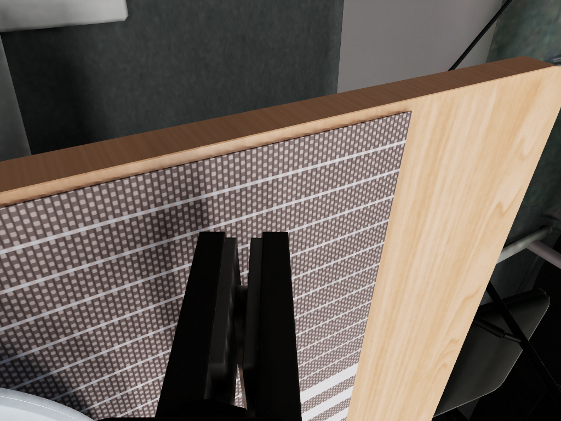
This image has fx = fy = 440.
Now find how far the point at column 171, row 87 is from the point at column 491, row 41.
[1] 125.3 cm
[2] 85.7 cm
[2] 85.7 cm
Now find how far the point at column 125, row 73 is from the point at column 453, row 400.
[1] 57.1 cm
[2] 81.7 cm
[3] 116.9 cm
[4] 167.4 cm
[3] 116.9 cm
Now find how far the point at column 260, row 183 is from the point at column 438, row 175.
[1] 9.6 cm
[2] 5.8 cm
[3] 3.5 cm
[1] 9.6 cm
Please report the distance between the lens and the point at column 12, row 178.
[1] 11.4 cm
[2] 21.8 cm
[1] 11.4 cm
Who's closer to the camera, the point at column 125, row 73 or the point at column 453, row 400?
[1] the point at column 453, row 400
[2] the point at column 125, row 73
[2] the point at column 125, row 73
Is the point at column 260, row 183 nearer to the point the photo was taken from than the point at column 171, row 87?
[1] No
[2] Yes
[2] Yes
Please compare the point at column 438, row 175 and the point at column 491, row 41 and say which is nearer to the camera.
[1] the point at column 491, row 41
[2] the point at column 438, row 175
[2] the point at column 438, row 175
